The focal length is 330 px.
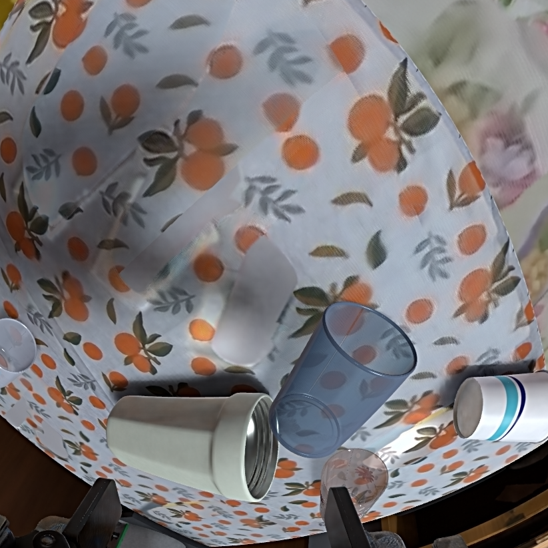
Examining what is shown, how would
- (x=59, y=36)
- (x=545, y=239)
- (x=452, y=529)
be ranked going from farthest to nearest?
(x=452, y=529) → (x=545, y=239) → (x=59, y=36)

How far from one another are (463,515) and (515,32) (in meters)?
1.902

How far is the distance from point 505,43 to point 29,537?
631 mm

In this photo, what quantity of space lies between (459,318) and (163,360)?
0.239 m

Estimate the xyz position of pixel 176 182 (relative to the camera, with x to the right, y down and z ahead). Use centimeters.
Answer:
(-6.0, -5.6, 19.3)

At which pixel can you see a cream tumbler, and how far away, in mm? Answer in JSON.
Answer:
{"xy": [175, 440], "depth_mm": 215}

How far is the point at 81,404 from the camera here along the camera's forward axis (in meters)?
0.314

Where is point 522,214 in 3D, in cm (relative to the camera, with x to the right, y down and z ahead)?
(40.6, -8.9, 42.9)

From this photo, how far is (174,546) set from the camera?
474 mm

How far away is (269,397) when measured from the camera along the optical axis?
0.256 meters

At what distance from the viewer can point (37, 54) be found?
0.152 m

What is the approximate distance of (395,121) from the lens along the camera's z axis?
0.166 m

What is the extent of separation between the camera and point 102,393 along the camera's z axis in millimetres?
297

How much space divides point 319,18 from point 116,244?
0.644ft

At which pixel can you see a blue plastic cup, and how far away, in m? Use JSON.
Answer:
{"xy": [327, 415], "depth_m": 0.186}

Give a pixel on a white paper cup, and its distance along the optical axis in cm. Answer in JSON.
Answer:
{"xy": [530, 418], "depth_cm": 19.6}

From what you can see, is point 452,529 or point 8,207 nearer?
point 8,207

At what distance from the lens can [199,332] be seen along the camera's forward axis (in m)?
0.245

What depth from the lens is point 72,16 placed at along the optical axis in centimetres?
14.1

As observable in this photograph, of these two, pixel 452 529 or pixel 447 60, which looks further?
pixel 452 529
